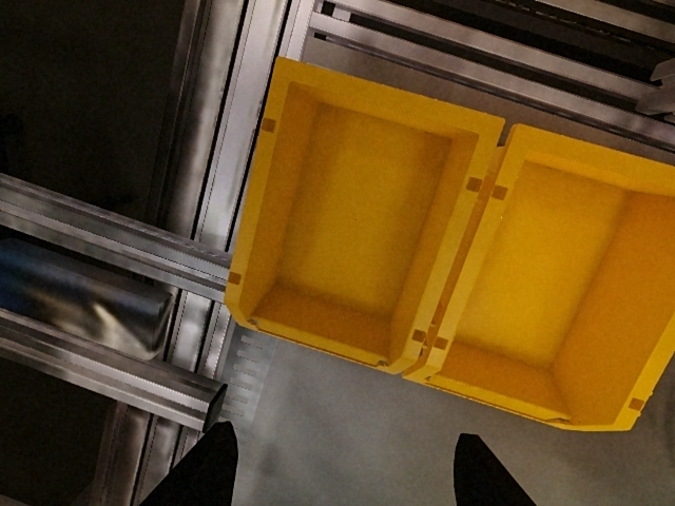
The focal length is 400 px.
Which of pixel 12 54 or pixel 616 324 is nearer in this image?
pixel 616 324

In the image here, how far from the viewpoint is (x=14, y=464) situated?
1429mm

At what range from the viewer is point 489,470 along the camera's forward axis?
79 mm

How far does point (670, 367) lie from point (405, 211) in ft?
0.748

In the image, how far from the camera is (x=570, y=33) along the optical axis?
0.258 meters

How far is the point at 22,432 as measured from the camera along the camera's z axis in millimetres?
1389

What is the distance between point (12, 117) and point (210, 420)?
1.198 m

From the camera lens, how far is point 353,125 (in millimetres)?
278

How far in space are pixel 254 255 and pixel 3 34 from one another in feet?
4.346

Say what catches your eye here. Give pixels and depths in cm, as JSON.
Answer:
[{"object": "yellow bin", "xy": [331, 240], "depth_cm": 29.9}]

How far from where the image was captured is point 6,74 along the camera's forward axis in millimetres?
1092

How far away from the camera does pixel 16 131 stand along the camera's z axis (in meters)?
1.090

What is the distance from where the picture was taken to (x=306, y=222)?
0.298 m

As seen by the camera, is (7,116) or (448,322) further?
(7,116)

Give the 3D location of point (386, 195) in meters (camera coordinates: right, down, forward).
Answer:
(0.035, -0.041, 0.286)

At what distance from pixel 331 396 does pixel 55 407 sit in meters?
1.445

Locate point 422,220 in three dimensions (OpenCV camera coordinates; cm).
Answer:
(6.2, -2.3, 28.8)

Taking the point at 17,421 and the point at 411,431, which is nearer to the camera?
the point at 411,431
